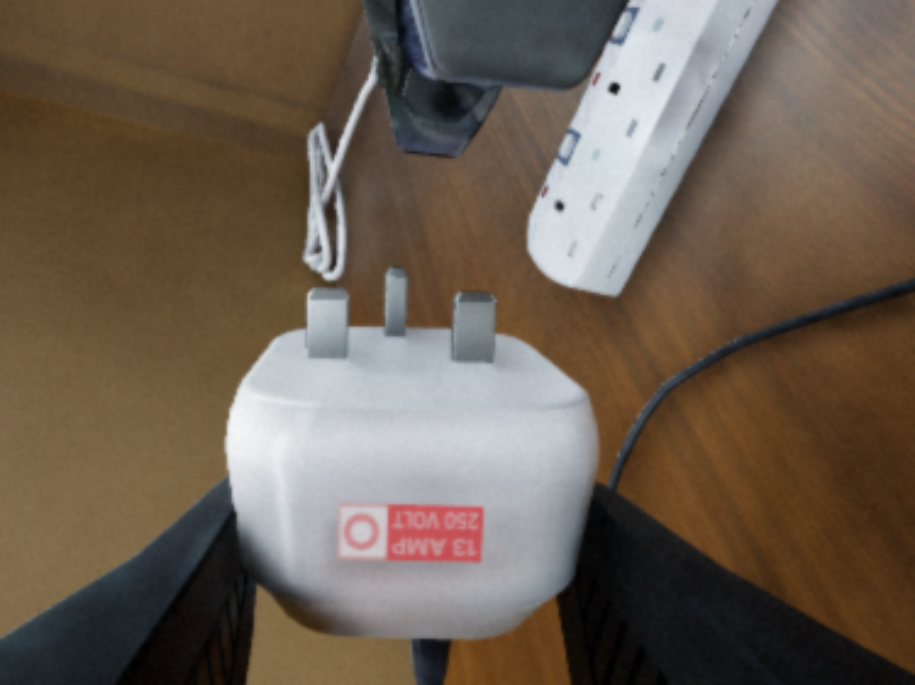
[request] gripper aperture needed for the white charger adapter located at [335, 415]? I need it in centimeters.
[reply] My estimate is 4.6 cm.
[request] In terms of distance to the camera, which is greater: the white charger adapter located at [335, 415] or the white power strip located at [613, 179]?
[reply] I'd go with the white power strip.
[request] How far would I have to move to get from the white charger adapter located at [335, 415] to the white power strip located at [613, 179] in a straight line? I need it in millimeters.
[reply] 240 mm
